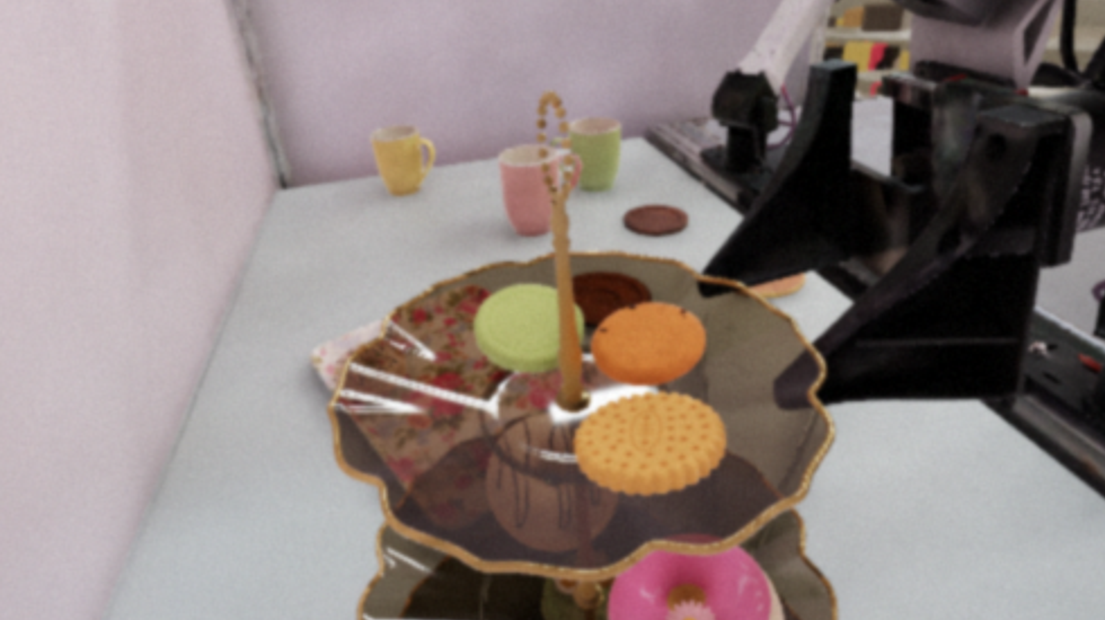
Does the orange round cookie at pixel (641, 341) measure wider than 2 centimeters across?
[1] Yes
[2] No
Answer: 1
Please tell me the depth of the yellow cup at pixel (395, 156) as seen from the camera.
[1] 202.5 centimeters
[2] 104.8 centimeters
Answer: 2
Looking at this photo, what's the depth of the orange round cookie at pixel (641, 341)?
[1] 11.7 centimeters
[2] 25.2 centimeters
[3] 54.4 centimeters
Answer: 2
